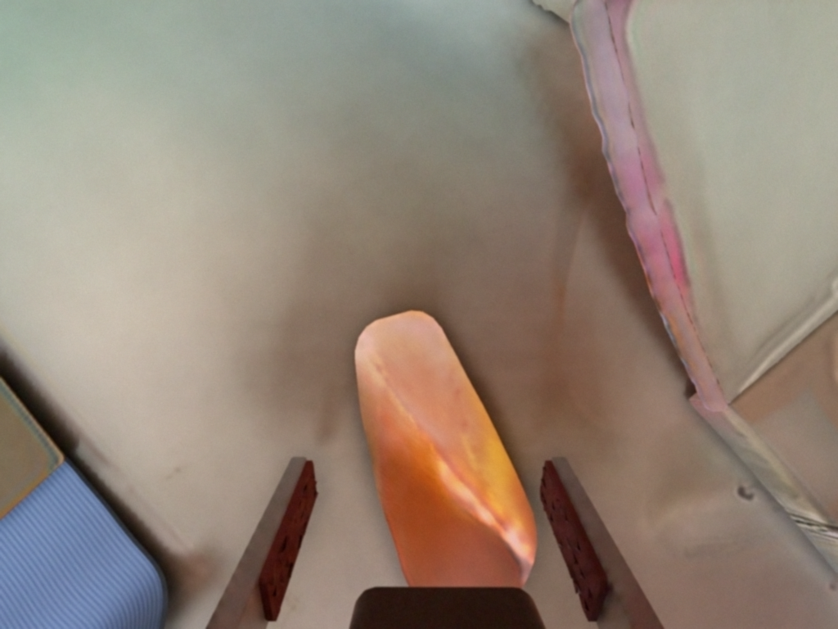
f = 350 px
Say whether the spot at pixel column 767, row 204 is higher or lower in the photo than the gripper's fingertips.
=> higher
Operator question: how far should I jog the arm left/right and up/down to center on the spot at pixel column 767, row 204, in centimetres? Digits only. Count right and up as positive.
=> 11.2, 9.1
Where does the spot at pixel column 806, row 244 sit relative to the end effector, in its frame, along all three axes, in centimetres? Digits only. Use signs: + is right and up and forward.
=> 13.7, 7.7, 3.1
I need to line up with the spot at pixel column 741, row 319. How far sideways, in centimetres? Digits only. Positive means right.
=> 11.2
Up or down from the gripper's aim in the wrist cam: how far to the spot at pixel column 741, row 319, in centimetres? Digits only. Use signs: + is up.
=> 5.2
